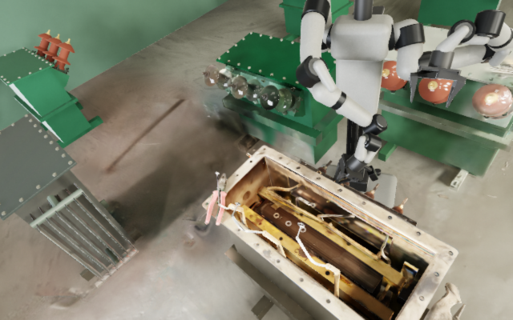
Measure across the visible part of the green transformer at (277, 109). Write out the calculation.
True size ≈ 99.7 cm
Endpoints: (237, 42), (310, 163)
Size in the image = √((310 - 237)² + (163 - 42)²) = 141 px
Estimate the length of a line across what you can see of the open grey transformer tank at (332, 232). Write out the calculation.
True size ≈ 62.6 cm
Endpoints: (228, 232), (427, 232)
Size in the image = 427 - 228 = 199 px
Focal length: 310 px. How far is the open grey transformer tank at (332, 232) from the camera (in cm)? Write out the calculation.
Depth = focal length × true size / size in the image = 310 × 62.6 / 199 = 97.5 cm
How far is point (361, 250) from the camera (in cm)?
109.3
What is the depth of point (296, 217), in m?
1.232
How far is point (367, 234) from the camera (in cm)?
115.1
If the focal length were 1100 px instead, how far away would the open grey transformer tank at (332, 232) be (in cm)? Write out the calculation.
Depth = focal length × true size / size in the image = 1100 × 62.6 / 199 = 346.0 cm
